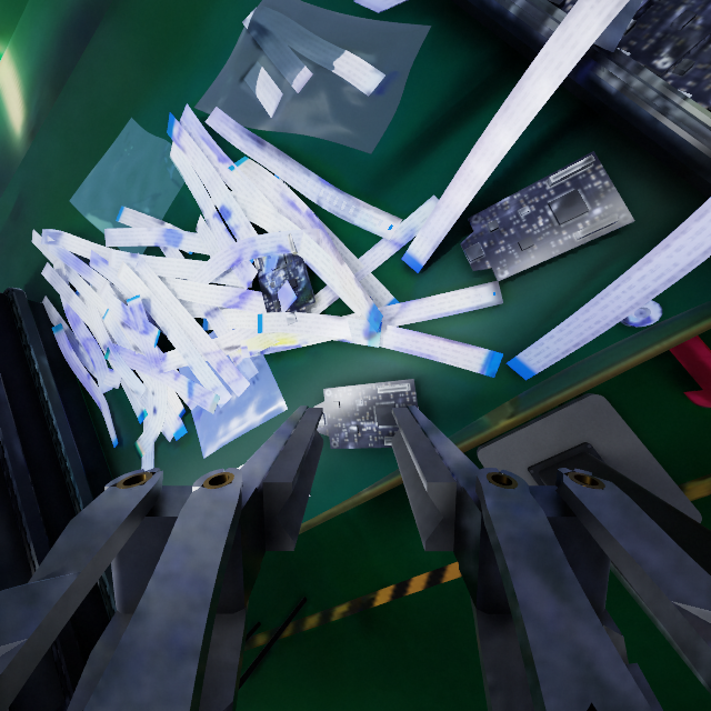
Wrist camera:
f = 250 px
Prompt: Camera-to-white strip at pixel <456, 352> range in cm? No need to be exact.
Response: 15

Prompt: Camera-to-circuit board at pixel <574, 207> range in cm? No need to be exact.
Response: 13

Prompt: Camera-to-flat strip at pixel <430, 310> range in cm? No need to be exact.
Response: 16

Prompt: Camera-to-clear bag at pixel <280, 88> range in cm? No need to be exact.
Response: 19

